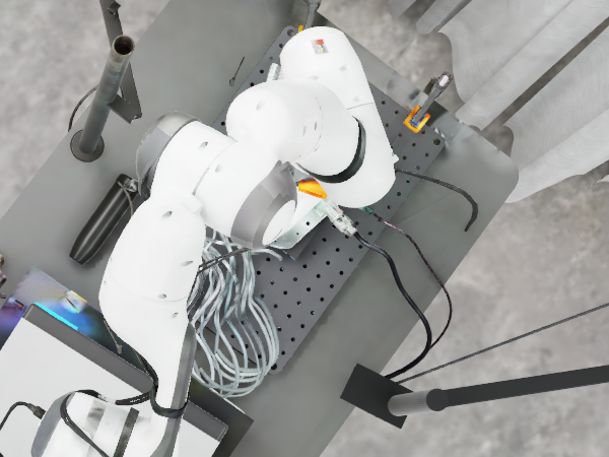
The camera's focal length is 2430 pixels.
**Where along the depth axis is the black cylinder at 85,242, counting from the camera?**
12 feet

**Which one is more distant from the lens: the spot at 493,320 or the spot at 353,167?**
the spot at 493,320

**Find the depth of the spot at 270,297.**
12 feet

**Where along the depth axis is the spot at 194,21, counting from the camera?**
12 feet

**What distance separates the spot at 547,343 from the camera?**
15 feet

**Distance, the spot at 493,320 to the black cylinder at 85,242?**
4 feet

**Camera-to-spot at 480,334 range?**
15 feet

